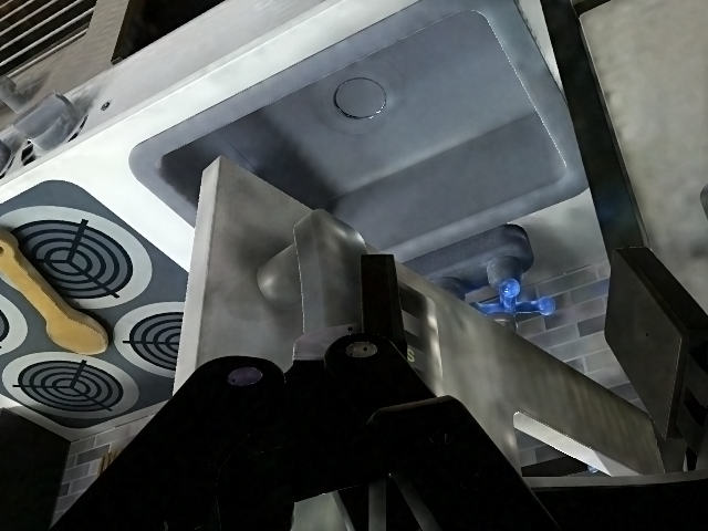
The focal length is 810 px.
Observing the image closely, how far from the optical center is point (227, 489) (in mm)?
120

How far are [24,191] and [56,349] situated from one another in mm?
191

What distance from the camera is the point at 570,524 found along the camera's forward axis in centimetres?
9.0

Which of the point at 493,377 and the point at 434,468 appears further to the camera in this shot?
the point at 493,377

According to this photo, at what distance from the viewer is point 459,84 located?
21.64 inches

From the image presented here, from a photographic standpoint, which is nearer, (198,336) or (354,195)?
(198,336)

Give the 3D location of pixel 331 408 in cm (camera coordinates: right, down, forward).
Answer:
(-0.3, 2.1, 11.9)

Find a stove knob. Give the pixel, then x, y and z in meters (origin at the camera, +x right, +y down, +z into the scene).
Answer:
(53,124), at (-0.200, -0.094, 0.539)

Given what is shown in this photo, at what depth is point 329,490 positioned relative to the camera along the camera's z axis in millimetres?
125

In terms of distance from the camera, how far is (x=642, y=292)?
0.150 meters

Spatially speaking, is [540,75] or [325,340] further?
[540,75]

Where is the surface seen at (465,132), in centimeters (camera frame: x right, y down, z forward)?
(8.0, -9.6, 58.3)

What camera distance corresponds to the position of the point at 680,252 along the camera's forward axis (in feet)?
0.815

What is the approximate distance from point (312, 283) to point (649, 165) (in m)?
0.147

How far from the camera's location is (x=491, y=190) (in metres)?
0.555

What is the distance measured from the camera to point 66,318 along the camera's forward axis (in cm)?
62.2

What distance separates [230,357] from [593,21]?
0.851 feet

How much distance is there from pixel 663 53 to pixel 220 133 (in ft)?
1.154
